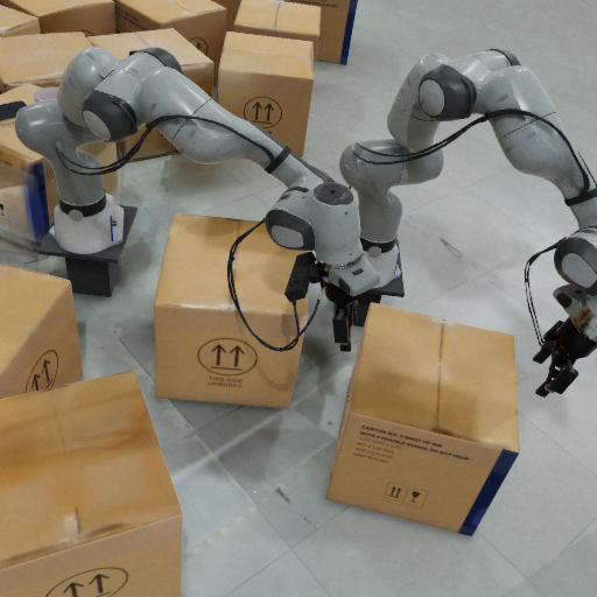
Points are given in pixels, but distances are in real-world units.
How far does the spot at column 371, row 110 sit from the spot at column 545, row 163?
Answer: Looks like 1.85 meters.
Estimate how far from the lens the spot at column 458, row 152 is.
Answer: Roughly 2.79 meters.
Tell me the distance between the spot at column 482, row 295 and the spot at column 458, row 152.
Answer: Close to 0.89 meters.
